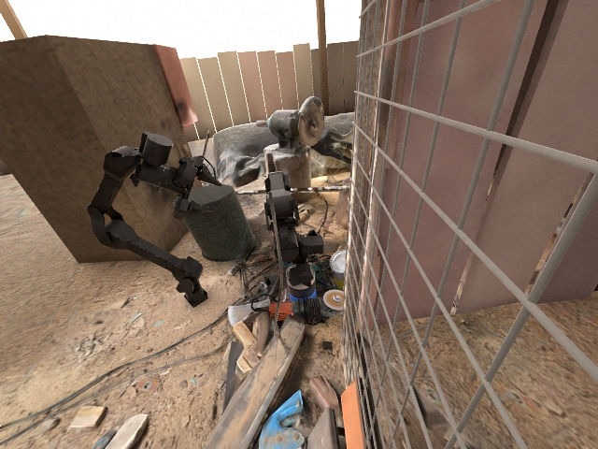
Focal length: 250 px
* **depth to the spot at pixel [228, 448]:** 50 centimetres
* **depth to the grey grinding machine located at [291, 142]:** 134 centimetres
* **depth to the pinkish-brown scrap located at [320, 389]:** 63 centimetres
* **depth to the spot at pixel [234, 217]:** 105 centimetres
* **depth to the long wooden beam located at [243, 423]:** 54 centimetres
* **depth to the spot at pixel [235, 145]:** 211 centimetres
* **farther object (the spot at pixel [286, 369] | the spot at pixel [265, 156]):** the spot at pixel [265, 156]
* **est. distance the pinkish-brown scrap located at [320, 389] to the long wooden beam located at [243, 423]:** 19 centimetres
